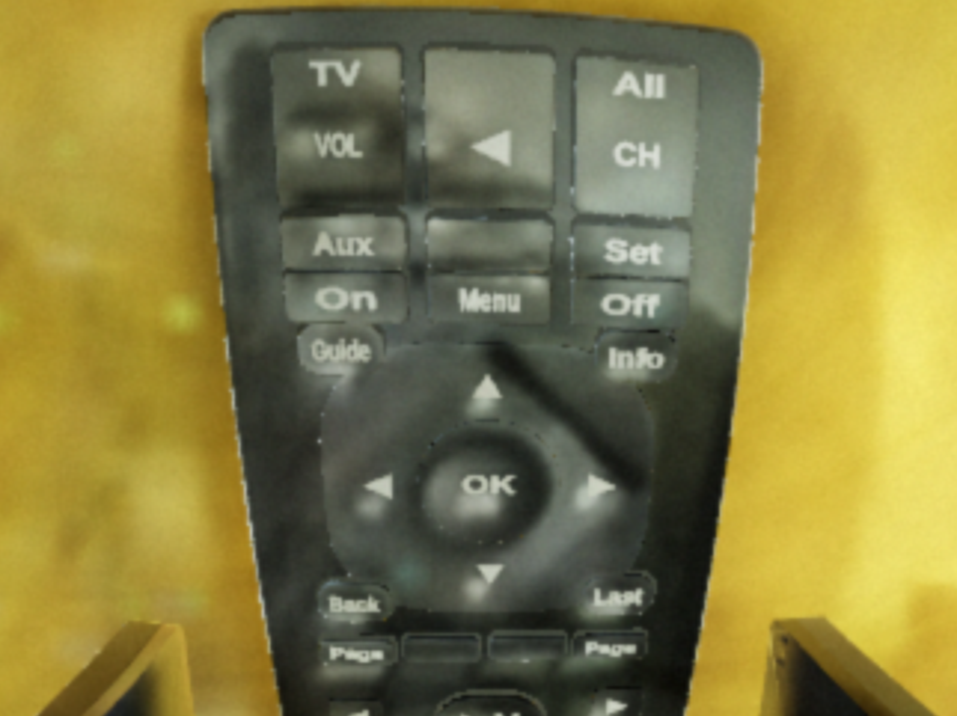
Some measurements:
Fingertips: closer than 9 centimeters to the point at <765, 429>?
(A) No
(B) Yes
=> B
Fingertips: closer than 6 centimeters to the point at <931, 595>?
(A) Yes
(B) No
=> B
